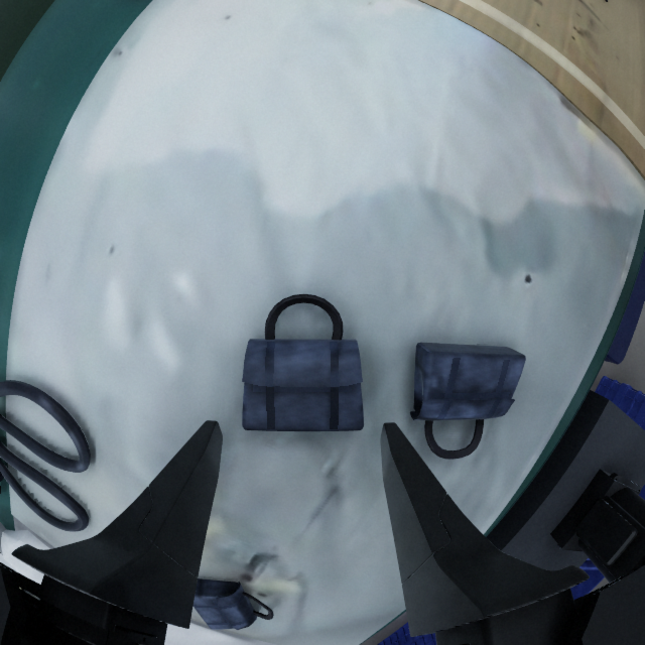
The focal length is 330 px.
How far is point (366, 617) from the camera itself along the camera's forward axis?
16.5 cm

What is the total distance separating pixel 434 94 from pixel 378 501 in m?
0.189

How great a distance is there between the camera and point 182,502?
7.7 centimetres

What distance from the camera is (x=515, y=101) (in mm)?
113

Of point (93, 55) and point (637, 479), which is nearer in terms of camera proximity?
point (93, 55)

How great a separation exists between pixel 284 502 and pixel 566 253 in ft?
0.596

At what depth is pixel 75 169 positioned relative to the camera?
0.366 feet

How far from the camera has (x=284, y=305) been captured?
0.395 feet

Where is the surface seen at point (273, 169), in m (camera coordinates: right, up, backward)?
(-0.019, 0.059, -0.117)

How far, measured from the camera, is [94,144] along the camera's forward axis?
110mm

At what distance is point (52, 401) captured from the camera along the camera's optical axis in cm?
12.3

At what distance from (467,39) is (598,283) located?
0.139 meters

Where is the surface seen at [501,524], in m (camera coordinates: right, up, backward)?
(0.124, -0.140, -0.176)

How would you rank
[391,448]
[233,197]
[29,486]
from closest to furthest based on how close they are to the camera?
[391,448], [233,197], [29,486]

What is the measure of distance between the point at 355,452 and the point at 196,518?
0.250 feet

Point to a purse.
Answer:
(321, 373)

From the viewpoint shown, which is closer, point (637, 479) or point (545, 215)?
point (545, 215)

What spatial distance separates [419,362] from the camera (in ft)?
0.405

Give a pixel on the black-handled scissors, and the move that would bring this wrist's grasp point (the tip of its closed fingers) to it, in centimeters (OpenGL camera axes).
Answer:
(70, 423), offset (-11.6, -1.1, -1.3)
